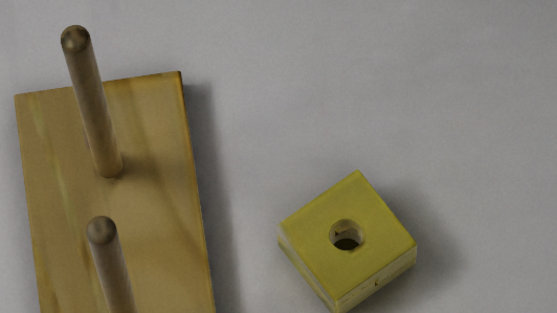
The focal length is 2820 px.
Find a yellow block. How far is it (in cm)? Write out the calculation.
Location: (311, 250)
Endpoints: (316, 197), (380, 282)
Apparent span = sqrt((380 - 316)^2 + (282 - 197)^2) = 106 px
Physical span ≈ 5.3 cm
Distance = focal length * physical span / apparent span = 2820 * 5.3 / 106 = 141.0 cm
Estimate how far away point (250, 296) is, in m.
1.426
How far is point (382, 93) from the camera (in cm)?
145.5
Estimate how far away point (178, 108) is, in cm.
143.9
